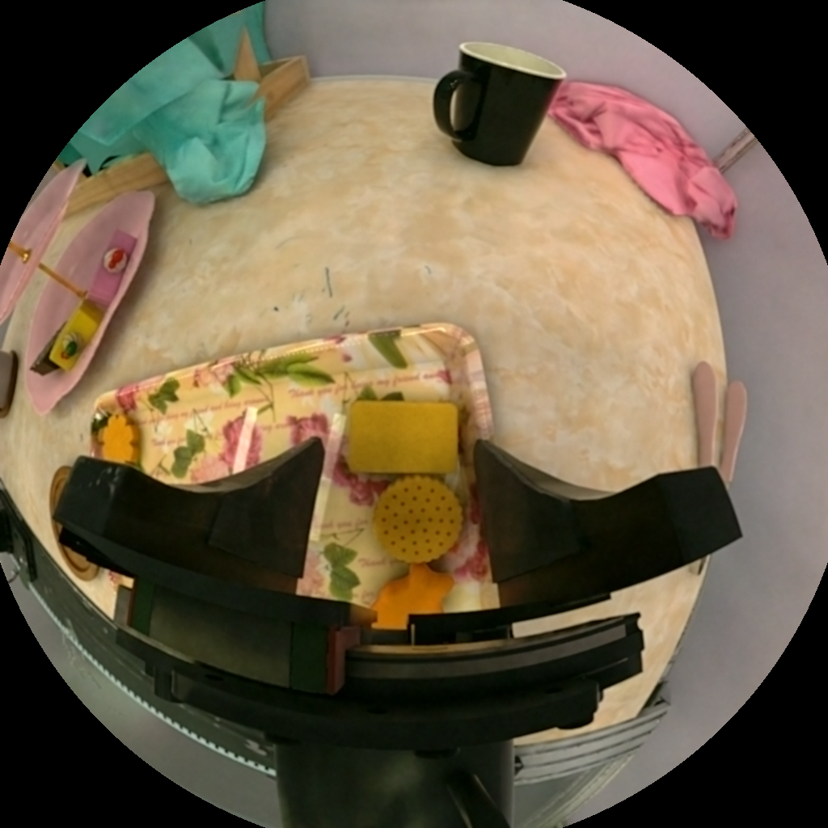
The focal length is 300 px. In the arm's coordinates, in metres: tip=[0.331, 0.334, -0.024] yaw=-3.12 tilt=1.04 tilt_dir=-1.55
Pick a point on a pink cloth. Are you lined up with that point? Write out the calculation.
Pink cloth: pixel (611, 135)
Spot straight below the gripper: (398, 437)
Offset right in the image ≈ 0.247 m
Offset up in the image ≈ 0.359 m
Image right, in the arm's axes = (cos(yaw), sin(yaw)) = (cos(-3.12), sin(-3.12)) = (-1.000, -0.022)
Image up, in the arm's axes = (-sin(yaw), cos(yaw)) = (0.022, -1.000)
Move = offset right * image right + offset up * image up = 0.247 * (-1.000, -0.022) + 0.359 * (0.022, -1.000) = (-0.239, -0.364) m
New position = tip + move = (0.331, 0.334) + (-0.239, -0.364) = (0.092, -0.030) m
Length of the move = sqrt((-0.239)^2 + (-0.364)^2) = 0.435 m
Lined up (within 0.02 m)? 0.435 >= 0.02, so no
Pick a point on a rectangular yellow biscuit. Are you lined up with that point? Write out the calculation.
Rectangular yellow biscuit: pixel (410, 432)
Spot straight below the gripper: (398, 437)
Offset right in the image ≈ 0.006 m
Offset up in the image ≈ 0.002 m
Image right, in the arm's axes = (cos(yaw), sin(yaw)) = (cos(-3.12), sin(-3.12)) = (-1.000, -0.022)
Image up, in the arm's axes = (-sin(yaw), cos(yaw)) = (0.022, -1.000)
Move = offset right * image right + offset up * image up = 0.006 * (-1.000, -0.022) + 0.002 * (0.022, -1.000) = (-0.006, -0.002) m
New position = tip + move = (0.331, 0.334) + (-0.006, -0.002) = (0.325, 0.332) m
Length of the move = sqrt((-0.006)^2 + (-0.002)^2) = 0.006 m
Lined up (within 0.02 m)? 0.006 < 0.02, so yes
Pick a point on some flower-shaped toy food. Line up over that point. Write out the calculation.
Flower-shaped toy food: pixel (124, 427)
Spot straight below the gripper: (398, 437)
Offset right in the image ≈ -0.204 m
Offset up in the image ≈ -0.001 m
Image right, in the arm's axes = (cos(yaw), sin(yaw)) = (cos(-3.12), sin(-3.12)) = (-1.000, -0.022)
Image up, in the arm's axes = (-sin(yaw), cos(yaw)) = (0.022, -1.000)
Move = offset right * image right + offset up * image up = -0.204 * (-1.000, -0.022) + (-0.001) * (0.022, -1.000) = (0.204, 0.005) m
New position = tip + move = (0.331, 0.334) + (0.204, 0.005) = (0.535, 0.339) m
Length of the move = sqrt(0.204^2 + 0.005^2) = 0.204 m
Lined up to begin with (within 0.02 m)? 0.204 >= 0.02, so no
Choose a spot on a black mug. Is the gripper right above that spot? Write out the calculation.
Black mug: pixel (502, 88)
Spot straight below the gripper: (398, 437)
Offset right in the image ≈ 0.066 m
Offset up in the image ≈ 0.238 m
Image right, in the arm's axes = (cos(yaw), sin(yaw)) = (cos(-3.12), sin(-3.12)) = (-1.000, -0.022)
Image up, in the arm's axes = (-sin(yaw), cos(yaw)) = (0.022, -1.000)
Move = offset right * image right + offset up * image up = 0.066 * (-1.000, -0.022) + 0.238 * (0.022, -1.000) = (-0.061, -0.239) m
New position = tip + move = (0.331, 0.334) + (-0.061, -0.239) = (0.270, 0.095) m
Length of the move = sqrt((-0.061)^2 + (-0.239)^2) = 0.247 m
Lined up (within 0.02 m)? 0.247 >= 0.02, so no
